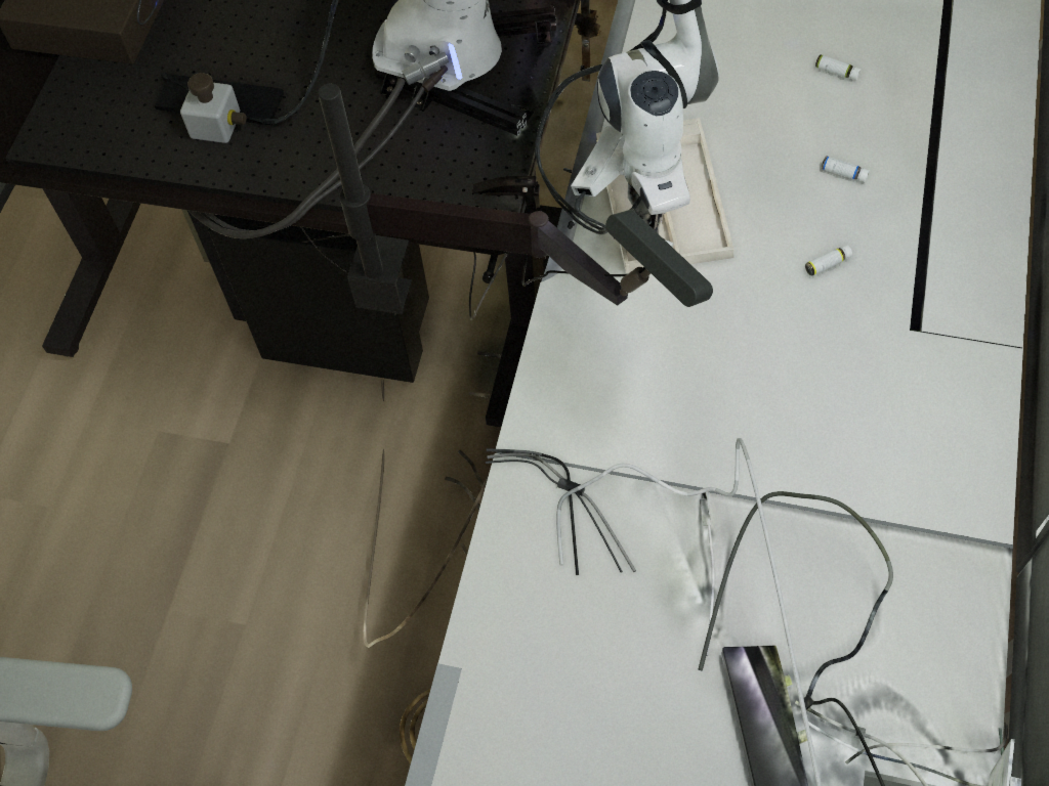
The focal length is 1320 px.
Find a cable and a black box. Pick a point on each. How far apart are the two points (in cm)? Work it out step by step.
Cable: pixel (884, 551), depth ~ 181.1 cm
Black box: pixel (755, 679), depth ~ 179.2 cm
Gap in the image plane ~ 25.0 cm
Depth gap = 181.1 - 179.2 = 1.9 cm
Straight-line distance = sqrt(gap in the image plane**2 + depth gap**2) = sqrt(25.0**2 + 1.9**2) = 25.1 cm
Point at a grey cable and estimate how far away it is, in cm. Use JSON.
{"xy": [651, 476], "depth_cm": 193.2}
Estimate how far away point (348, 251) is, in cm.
250.6
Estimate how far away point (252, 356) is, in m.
2.972
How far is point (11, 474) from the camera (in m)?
2.849
